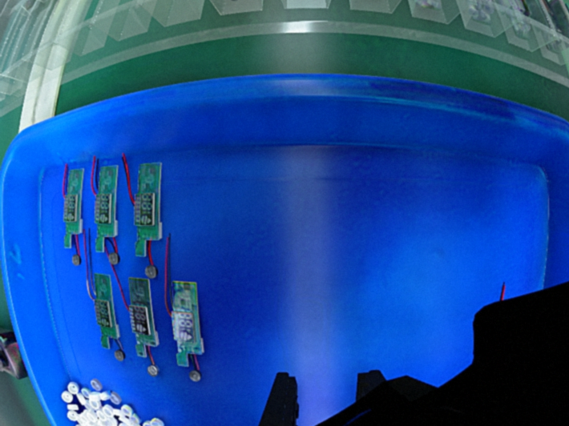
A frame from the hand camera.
> Sideways move to line up with the green circuit board @ (109,318), please. Roughly is fine. Answer in a sentence.
That's 0.11m to the left.
> Does the point at (508,125) lie left or right of the jaws? Tell me briefly.
Right, no doubt.
> For the fingertips to meet the point at (382,333), what sideways, vertical and forward/back shift is required? Roughly is fine. Answer in a sentence.
The fingertips need to go 0.03m to the right, 0.00m up and 0.04m forward.
> Is the point at (217,70) on the gripper's right or left side? Tell me briefly.
Going by the photo, left.
> how far till the fingertips are even with the green circuit board @ (109,318)
Roughly is fine. Answer in a sentence.
The green circuit board @ (109,318) is 0.03m ahead.
